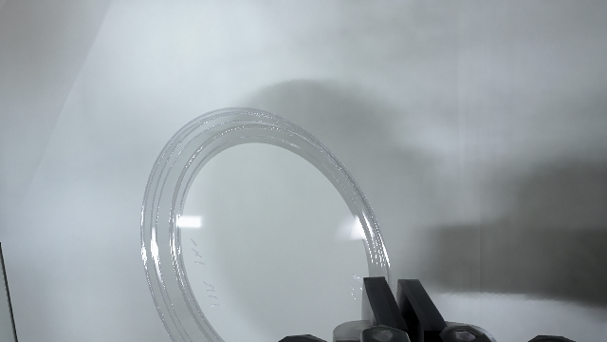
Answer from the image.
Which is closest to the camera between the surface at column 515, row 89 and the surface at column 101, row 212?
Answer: When the surface at column 515, row 89 and the surface at column 101, row 212 are compared by distance to the camera, the closer is the surface at column 515, row 89.
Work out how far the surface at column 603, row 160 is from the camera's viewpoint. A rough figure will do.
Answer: Seen from the camera, the surface at column 603, row 160 lies at a depth of 15 centimeters.
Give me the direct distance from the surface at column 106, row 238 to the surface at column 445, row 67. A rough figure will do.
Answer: Measured point to point, the surface at column 106, row 238 and the surface at column 445, row 67 are 22 centimeters apart.
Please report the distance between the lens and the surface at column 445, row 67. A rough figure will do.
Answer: Looking through the camera, the surface at column 445, row 67 is about 17 centimeters away.
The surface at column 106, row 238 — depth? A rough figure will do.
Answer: The depth of the surface at column 106, row 238 is 30 centimeters.
